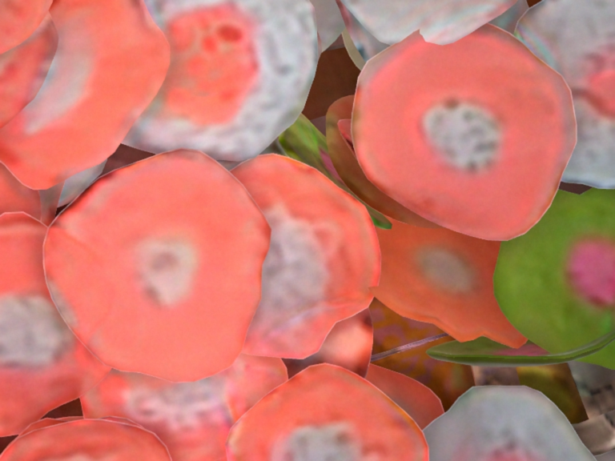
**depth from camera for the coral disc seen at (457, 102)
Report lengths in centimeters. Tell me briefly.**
Approximately 54.4 cm.

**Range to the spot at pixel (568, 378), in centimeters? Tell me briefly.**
Roughly 59.3 cm.

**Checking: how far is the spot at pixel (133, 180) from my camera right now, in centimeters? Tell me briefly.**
It's 55.2 cm away.

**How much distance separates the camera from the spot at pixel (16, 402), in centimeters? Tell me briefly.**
Depth: 54.4 cm.

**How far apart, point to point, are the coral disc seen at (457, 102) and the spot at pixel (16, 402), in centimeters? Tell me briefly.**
16.7 cm

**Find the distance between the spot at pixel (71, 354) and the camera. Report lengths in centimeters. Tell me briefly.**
Somewhere near 54.8 cm.

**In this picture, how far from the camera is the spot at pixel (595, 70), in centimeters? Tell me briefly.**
Somewhere near 55.2 cm.

